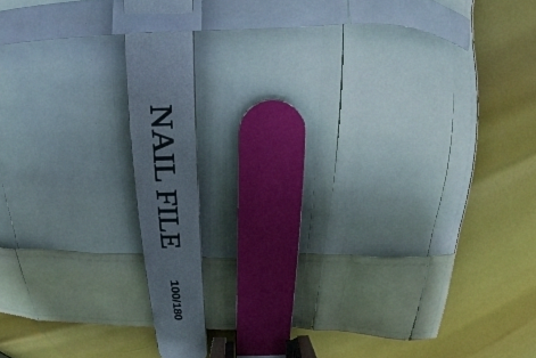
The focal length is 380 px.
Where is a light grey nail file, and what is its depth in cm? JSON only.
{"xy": [153, 83], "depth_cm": 10.3}
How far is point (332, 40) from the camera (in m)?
0.10
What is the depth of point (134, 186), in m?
0.12
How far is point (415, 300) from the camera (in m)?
0.12
